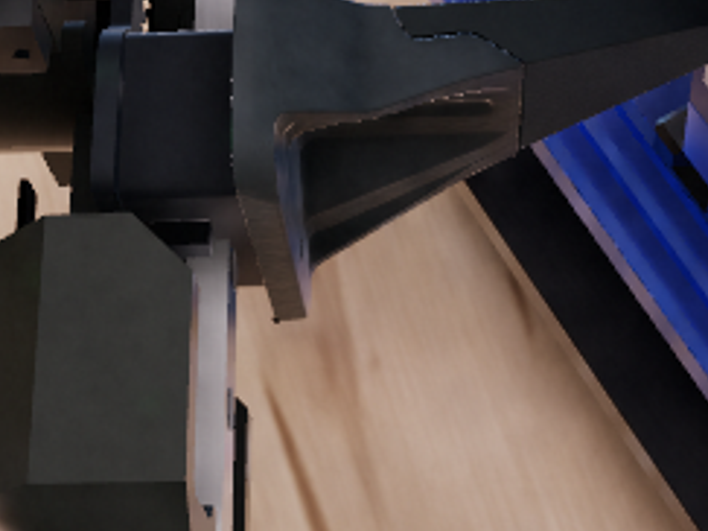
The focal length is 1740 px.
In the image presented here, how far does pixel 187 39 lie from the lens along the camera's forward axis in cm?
22.8

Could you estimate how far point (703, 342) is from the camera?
313 millimetres

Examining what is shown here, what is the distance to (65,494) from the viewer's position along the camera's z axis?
197mm

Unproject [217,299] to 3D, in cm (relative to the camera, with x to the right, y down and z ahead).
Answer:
(-1.8, 0.4, 23.1)

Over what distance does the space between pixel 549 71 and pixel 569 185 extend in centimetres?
9.2

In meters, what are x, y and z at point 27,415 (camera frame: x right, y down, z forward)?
(-0.038, 0.017, 0.200)

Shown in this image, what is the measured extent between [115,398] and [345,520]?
0.16m

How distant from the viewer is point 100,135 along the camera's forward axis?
22.0cm

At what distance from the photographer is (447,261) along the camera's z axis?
37.3 cm

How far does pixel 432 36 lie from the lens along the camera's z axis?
23.5 cm

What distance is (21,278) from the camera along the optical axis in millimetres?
209

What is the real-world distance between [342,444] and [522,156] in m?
0.07

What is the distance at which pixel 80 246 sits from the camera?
0.679 feet

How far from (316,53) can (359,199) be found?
3.8 centimetres

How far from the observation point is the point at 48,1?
0.23m

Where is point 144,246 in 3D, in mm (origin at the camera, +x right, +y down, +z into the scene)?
(-25, -2, 207)

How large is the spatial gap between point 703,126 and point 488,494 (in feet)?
0.31

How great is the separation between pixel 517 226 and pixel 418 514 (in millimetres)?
62
